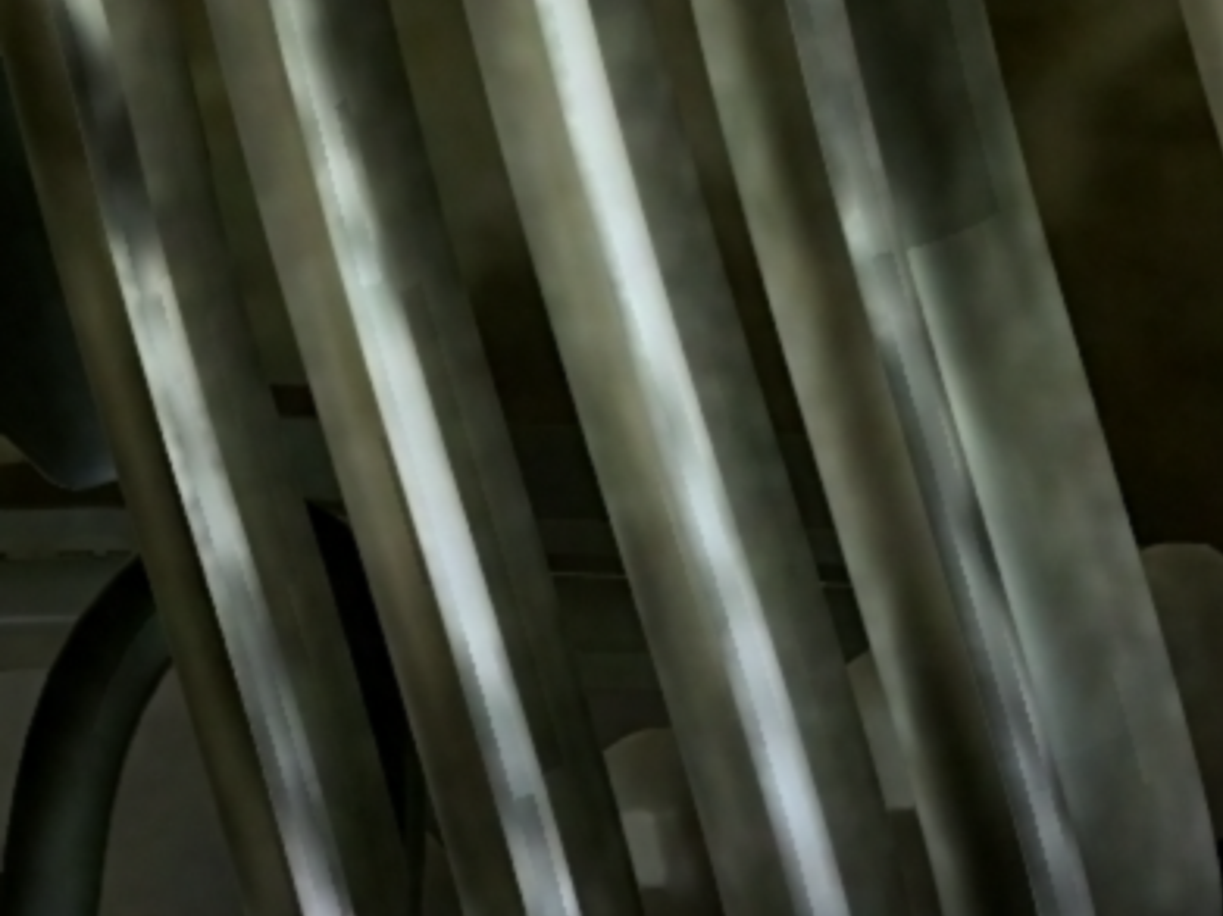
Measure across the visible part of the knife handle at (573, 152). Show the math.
Actual size ≈ 1.2 cm
Opposite edges: (507, 170), (681, 123)
Size in pixels = √((681 - 507)² + (170 - 123)²) = 180 px
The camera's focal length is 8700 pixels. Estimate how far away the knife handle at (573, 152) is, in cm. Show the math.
Distance = focal length × actual size / size in pixels = 8700 × 1.2 / 180 = 58.0 cm
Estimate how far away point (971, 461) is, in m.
0.519
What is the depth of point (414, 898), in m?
0.582
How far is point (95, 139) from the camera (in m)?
0.558
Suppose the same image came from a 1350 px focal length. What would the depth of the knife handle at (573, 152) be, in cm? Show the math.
Distance = focal length × actual size / size in pixels = 1350 × 1.2 / 180 = 9.0 cm
